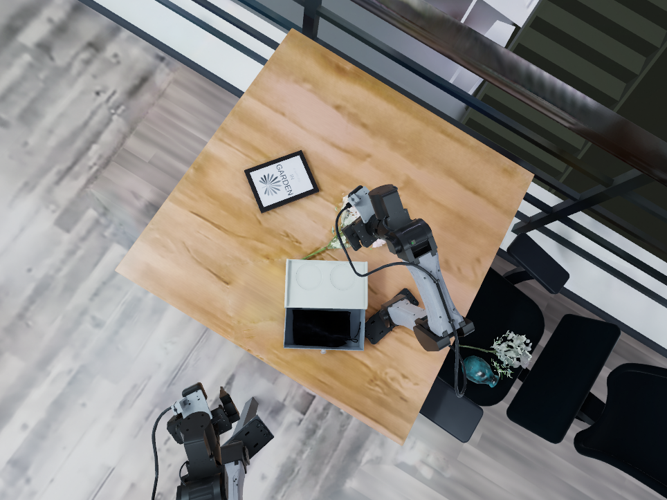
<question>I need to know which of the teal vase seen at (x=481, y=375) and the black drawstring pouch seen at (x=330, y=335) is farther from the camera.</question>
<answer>the teal vase</answer>
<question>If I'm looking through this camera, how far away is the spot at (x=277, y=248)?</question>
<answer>approx. 1.35 m</answer>
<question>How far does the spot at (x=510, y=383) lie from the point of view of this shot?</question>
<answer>approx. 1.70 m</answer>
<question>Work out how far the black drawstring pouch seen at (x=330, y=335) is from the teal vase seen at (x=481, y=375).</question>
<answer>approx. 0.67 m</answer>
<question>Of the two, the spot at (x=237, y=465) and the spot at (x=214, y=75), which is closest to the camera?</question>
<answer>the spot at (x=237, y=465)</answer>
